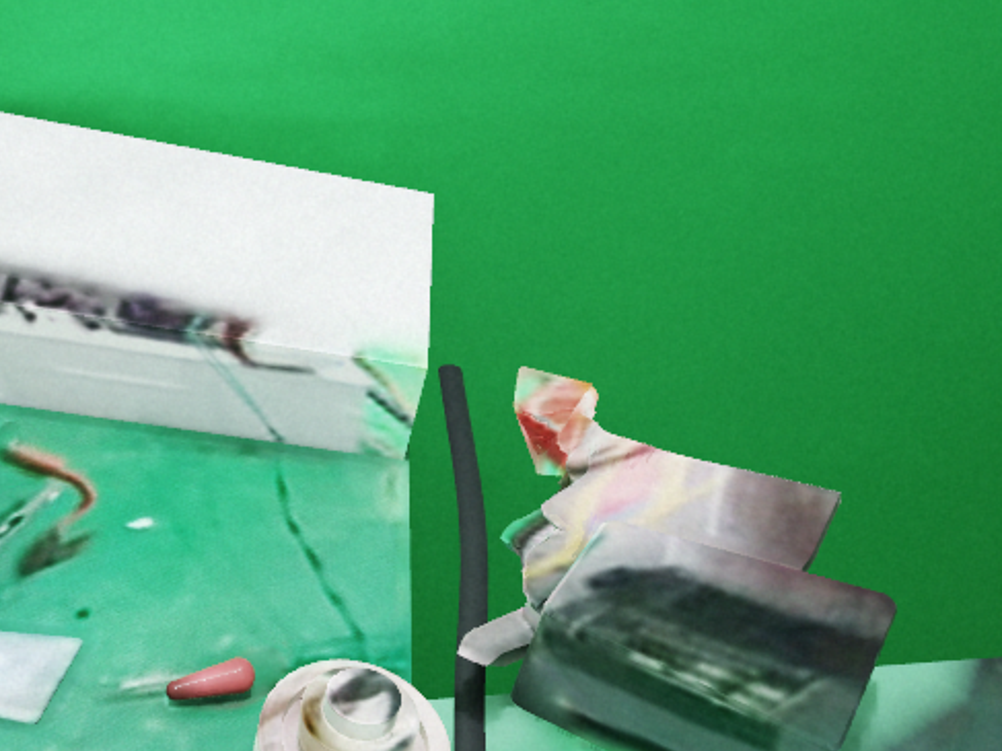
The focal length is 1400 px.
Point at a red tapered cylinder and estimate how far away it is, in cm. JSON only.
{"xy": [188, 686], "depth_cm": 54.3}
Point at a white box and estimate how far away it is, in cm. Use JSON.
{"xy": [215, 274], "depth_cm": 65.8}
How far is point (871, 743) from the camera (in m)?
0.616
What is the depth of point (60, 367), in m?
0.634
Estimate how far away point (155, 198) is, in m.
0.692
